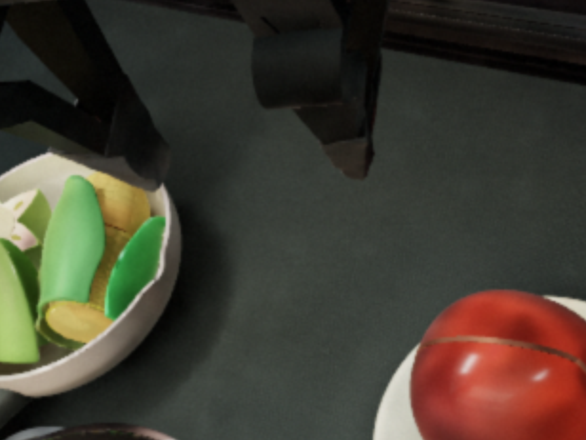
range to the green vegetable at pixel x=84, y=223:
405 millimetres.
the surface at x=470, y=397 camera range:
297 millimetres.
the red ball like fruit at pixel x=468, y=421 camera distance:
298 millimetres.
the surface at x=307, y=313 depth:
406 millimetres.
